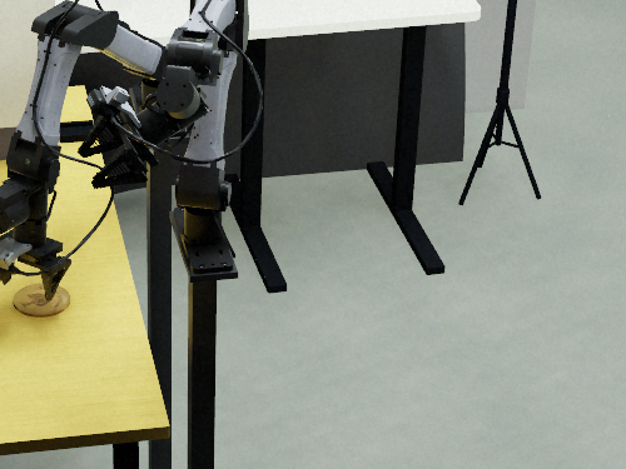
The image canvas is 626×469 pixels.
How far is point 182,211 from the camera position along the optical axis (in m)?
3.35

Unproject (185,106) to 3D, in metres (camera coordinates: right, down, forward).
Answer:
(-0.187, -0.188, 2.877)

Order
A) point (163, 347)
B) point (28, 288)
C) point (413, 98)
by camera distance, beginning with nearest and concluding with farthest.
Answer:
point (28, 288), point (163, 347), point (413, 98)

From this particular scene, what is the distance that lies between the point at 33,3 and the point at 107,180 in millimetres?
798

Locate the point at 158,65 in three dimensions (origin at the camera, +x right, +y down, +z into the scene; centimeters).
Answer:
(-28.2, -30.8, 355.6)

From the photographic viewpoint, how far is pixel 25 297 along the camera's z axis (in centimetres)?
350.1

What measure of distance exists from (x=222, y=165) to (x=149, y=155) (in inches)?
10.91

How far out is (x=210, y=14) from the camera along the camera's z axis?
306.6 cm

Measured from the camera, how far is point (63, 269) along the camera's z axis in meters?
3.41

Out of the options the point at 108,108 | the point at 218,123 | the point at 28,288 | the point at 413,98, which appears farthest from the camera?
the point at 413,98

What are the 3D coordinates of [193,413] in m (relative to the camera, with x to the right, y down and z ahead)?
(-0.212, 0.317, 3.455)

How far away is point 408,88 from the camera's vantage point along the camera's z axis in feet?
16.52

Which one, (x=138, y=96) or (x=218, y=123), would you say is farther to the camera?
(x=138, y=96)

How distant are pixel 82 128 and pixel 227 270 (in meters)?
0.93

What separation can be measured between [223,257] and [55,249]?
13.31 inches

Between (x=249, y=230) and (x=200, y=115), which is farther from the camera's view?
(x=249, y=230)

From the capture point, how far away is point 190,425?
3.48 metres

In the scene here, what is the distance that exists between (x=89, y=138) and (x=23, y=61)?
73.3 cm

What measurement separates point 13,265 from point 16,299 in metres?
0.16

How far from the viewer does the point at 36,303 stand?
137.21 inches

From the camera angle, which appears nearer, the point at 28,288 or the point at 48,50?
the point at 48,50

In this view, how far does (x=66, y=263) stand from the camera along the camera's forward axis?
3405 mm

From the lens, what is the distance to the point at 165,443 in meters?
4.07
